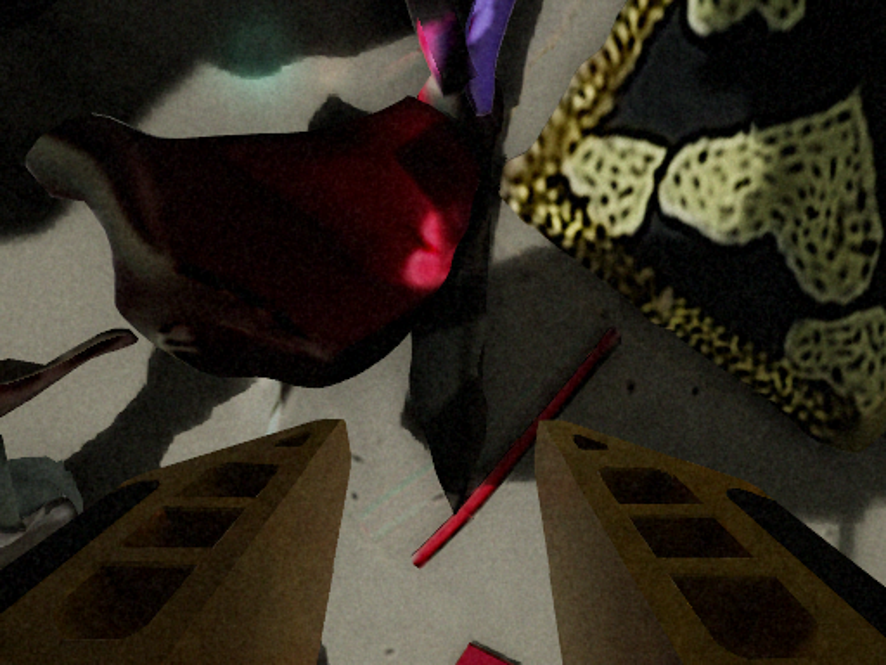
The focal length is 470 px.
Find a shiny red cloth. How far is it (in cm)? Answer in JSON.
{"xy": [365, 246], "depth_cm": 10.4}
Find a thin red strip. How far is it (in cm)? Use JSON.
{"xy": [603, 352], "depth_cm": 12.7}
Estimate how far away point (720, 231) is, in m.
0.12
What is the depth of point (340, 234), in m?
0.10
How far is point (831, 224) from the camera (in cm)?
12.1
